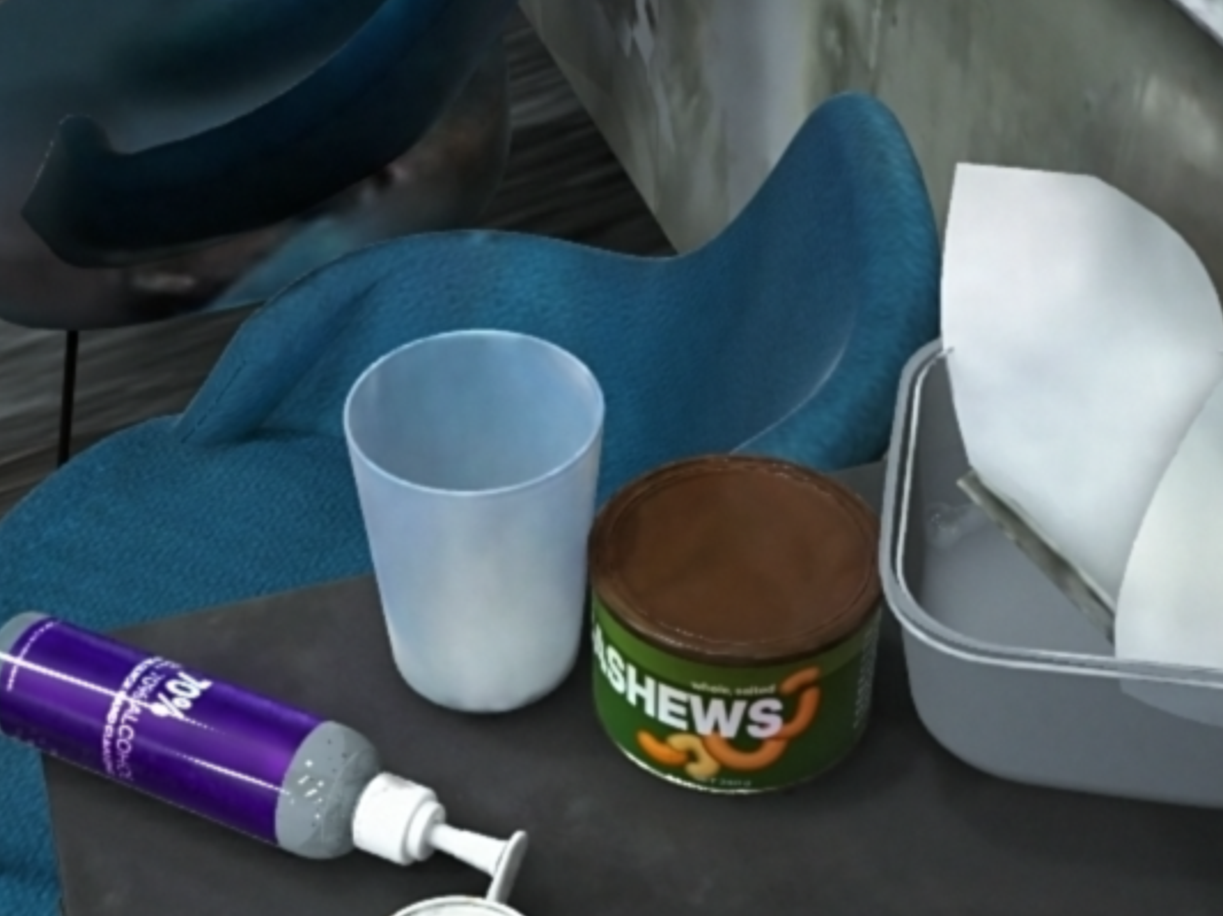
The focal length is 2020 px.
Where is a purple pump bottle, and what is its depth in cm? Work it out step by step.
Pixel: (88, 724)
Endpoints: (226, 825), (276, 700)
Size in pixels = √((276 - 226)² + (825 - 700)²) = 135 px
Physical size ≈ 4.7 cm
Distance from the camera = focal length · physical size / size in pixels = 2020 · 4.7 / 135 = 70.3 cm
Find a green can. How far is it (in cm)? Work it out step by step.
Pixel: (687, 747)
Endpoints: (592, 689), (871, 707)
Size in pixels = √((871 - 592)² + (707 - 689)²) = 280 px
Physical size ≈ 10.0 cm
Distance from the camera = focal length · physical size / size in pixels = 2020 · 10.0 / 280 = 72.1 cm
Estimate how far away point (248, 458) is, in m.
1.571
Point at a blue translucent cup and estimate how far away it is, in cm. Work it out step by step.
Pixel: (464, 430)
Endpoints: (474, 330), (474, 713)
Size in pixels = 713 - 330 = 383 px
Physical size ≈ 14.0 cm
Distance from the camera = focal length · physical size / size in pixels = 2020 · 14.0 / 383 = 73.8 cm
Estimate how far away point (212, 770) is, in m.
0.693
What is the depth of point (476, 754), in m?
0.742
